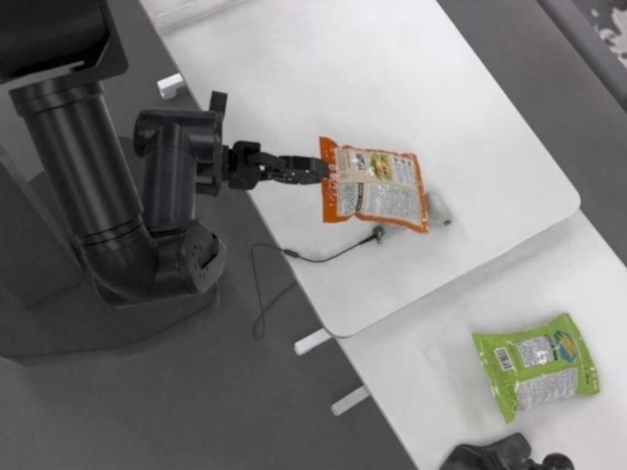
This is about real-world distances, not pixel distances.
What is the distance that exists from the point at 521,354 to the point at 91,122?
2.760 feet

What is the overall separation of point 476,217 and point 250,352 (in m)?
0.896

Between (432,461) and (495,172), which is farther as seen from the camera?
(495,172)

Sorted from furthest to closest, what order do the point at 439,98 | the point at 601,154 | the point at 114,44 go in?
the point at 601,154
the point at 439,98
the point at 114,44

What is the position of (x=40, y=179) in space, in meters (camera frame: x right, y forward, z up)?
(-0.747, 1.751, 0.152)

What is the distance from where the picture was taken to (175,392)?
1.852 m

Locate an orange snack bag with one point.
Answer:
(359, 183)

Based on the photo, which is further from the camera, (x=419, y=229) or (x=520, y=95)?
(x=520, y=95)

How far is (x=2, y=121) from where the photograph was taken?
2.108 m

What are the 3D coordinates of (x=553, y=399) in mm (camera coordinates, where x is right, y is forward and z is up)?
(455, 1212, -313)

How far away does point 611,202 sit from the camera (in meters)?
2.178

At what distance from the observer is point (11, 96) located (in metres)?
0.658

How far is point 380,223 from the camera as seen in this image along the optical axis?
1.218m

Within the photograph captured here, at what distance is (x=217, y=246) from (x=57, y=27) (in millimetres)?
333

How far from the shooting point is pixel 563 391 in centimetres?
117.9

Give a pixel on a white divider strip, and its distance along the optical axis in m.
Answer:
(198, 12), 1.398 m

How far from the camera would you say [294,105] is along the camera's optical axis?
4.417 ft

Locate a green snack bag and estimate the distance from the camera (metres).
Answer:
[553, 359], 1.159 metres

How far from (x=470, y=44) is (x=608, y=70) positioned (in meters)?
0.522

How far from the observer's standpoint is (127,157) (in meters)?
1.802
